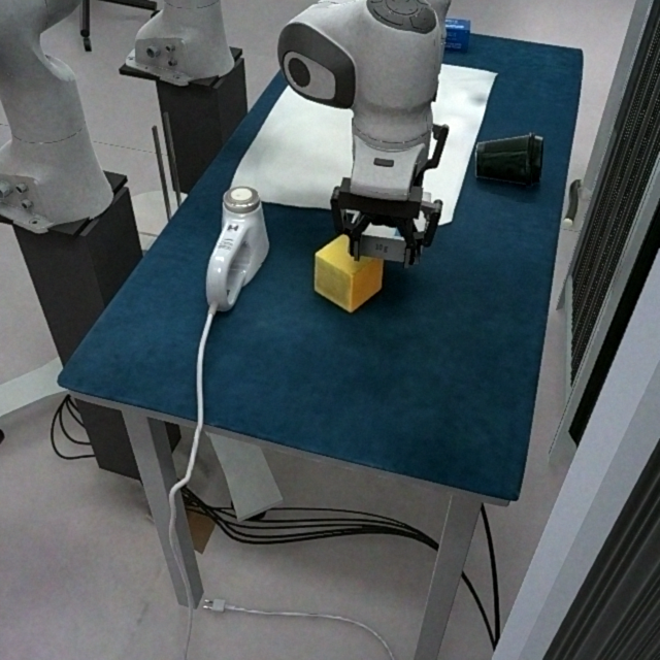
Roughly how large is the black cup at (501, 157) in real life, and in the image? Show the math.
Physical span ~ 8.4 cm
Opposite edges: (475, 156), (525, 159)
Span in pixels = sqrt((525 - 475)**2 + (159 - 156)**2) = 50 px
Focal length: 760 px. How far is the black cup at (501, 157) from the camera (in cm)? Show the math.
Distance = focal length * physical span / span in pixels = 760 * 8.4 / 50 = 127.7 cm
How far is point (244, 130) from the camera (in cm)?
143.0
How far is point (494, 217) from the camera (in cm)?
125.5
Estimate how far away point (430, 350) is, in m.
1.05
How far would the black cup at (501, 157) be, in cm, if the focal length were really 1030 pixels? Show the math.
Distance = focal length * physical span / span in pixels = 1030 * 8.4 / 50 = 173.0 cm
